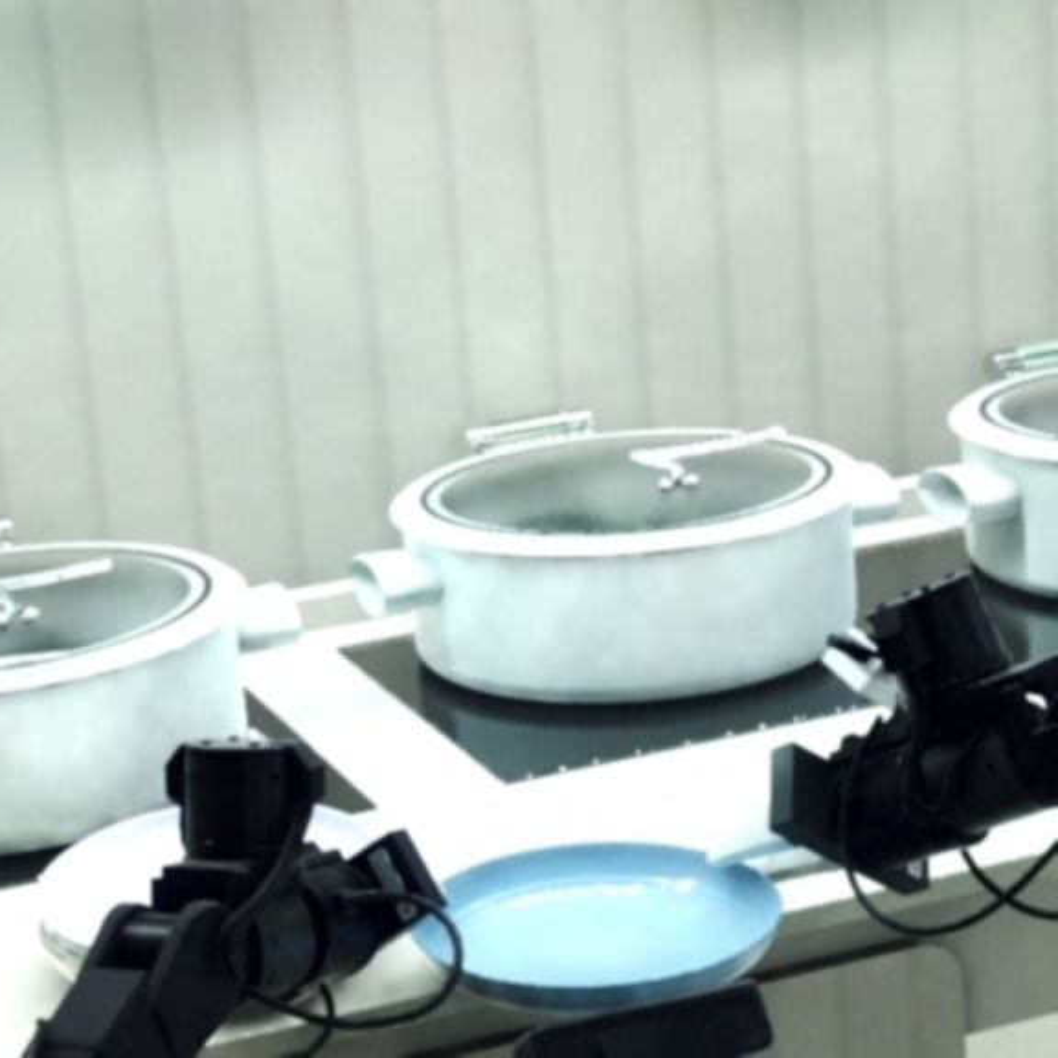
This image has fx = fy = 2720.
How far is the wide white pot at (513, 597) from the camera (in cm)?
190.3
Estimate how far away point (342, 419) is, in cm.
212.0
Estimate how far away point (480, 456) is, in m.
2.086
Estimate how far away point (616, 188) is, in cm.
215.2
